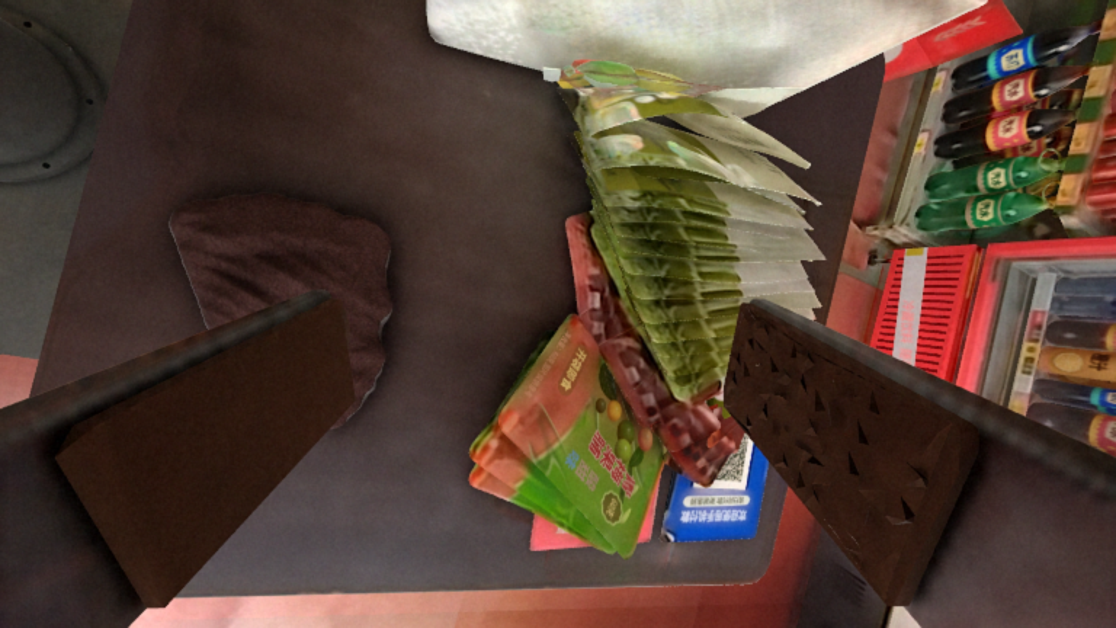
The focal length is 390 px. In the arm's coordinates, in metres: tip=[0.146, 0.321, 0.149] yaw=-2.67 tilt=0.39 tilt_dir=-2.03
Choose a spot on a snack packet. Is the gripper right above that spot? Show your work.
Snack packet: at (612, 85)
Spot straight below the gripper: (454, 303)
Error right in the image ≈ 0.091 m
Error up in the image ≈ 0.141 m
Image right, in the arm's axes = (cos(yaw), sin(yaw)) = (cos(-2.67), sin(-2.67)) = (-0.891, -0.454)
Image up, in the arm's axes = (-sin(yaw), cos(yaw)) = (0.454, -0.891)
Move = error right × image right + error up × image up = 0.091 × (-0.891, -0.454) + 0.141 × (0.454, -0.891) = (-0.017, -0.167) m
Target = tip + move = (0.146, 0.321) + (-0.017, -0.167) = (0.129, 0.154) m
Distance to move = √((-0.017)² + (-0.167)²) = 0.168 m
Lined up (within 0.02 m)? 0.168 ≥ 0.02, so no
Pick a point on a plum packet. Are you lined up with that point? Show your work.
Plum packet: at (555, 404)
Spot straight below the gripper: (454, 303)
Error right in the image ≈ 0.059 m
Error up in the image ≈ -0.064 m
Image right, in the arm's axes = (cos(yaw), sin(yaw)) = (cos(-2.67), sin(-2.67)) = (-0.891, -0.454)
Image up, in the arm's axes = (-sin(yaw), cos(yaw)) = (0.454, -0.891)
Move = error right × image right + error up × image up = 0.059 × (-0.891, -0.454) + (-0.064) × (0.454, -0.891) = (-0.082, 0.030) m
Target = tip + move = (0.146, 0.321) + (-0.082, 0.030) = (0.064, 0.351) m
Distance to move = √((-0.082)² + 0.030²) = 0.087 m
Lined up (within 0.02 m)? 0.087 ≥ 0.02, so no
